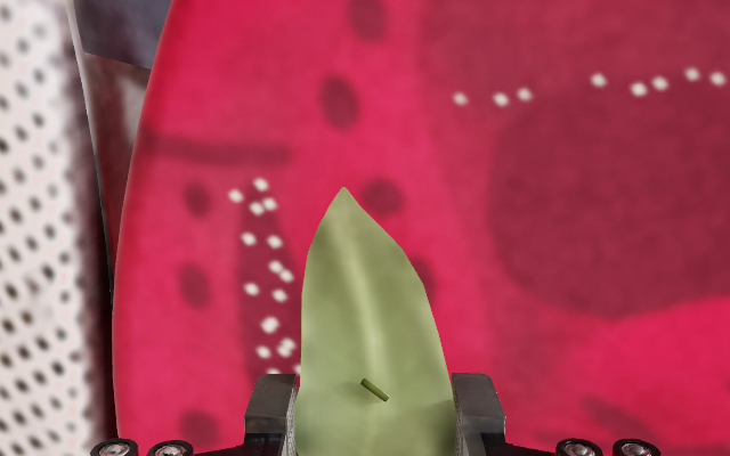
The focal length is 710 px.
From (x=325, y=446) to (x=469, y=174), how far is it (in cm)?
7.4

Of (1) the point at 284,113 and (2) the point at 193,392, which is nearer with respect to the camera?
(1) the point at 284,113

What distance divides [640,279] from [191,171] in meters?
0.116

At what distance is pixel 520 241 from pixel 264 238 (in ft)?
0.215

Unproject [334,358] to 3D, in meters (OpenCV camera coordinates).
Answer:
(-0.006, 0.025, 0.137)

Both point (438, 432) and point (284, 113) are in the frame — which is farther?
point (284, 113)

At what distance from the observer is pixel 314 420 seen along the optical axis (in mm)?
139

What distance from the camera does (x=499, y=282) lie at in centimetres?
18.1

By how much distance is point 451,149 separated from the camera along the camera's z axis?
0.173 metres

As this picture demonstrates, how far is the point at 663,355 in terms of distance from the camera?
7.14 inches

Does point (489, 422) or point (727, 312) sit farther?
point (727, 312)

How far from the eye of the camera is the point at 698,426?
0.609 feet

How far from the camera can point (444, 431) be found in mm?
137

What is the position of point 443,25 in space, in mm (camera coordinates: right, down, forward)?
(18, -47, 166)

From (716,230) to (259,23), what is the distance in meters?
0.121

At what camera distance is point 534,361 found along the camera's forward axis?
0.186m

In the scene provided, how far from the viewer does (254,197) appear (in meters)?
0.181
